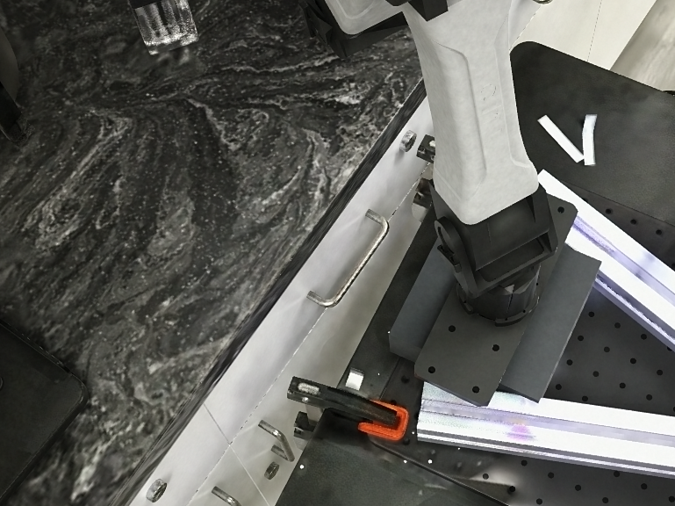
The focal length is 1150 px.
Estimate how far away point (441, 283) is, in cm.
100.5
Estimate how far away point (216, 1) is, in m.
1.050
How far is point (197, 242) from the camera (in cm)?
96.5
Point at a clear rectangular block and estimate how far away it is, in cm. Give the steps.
Position in the image: (170, 8)
Edge pixels: (136, 22), (188, 5)
Size in the image = √((188 − 136)² + (22 − 5)²) = 55 px
Physical size ≈ 4.7 cm
Depth = focal length × physical size / size in the image = 1150 × 4.7 / 55 = 98.3 cm
